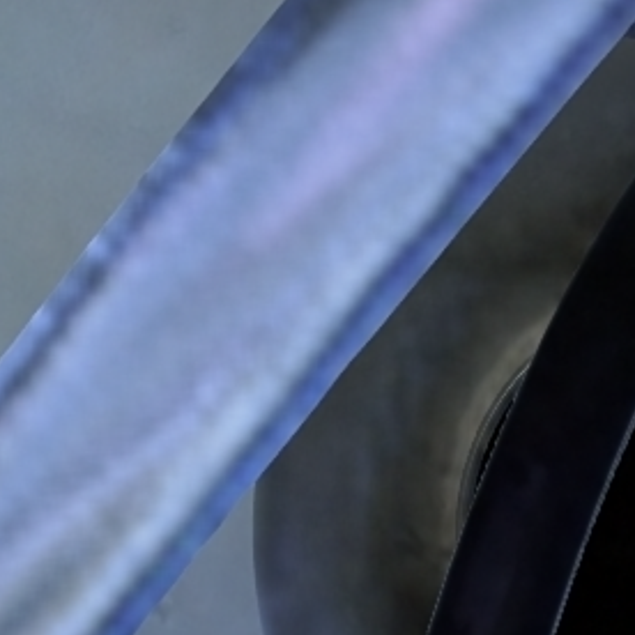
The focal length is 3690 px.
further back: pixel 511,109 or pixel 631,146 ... pixel 631,146
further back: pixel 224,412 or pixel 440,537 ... pixel 440,537
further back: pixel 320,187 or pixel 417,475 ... pixel 417,475
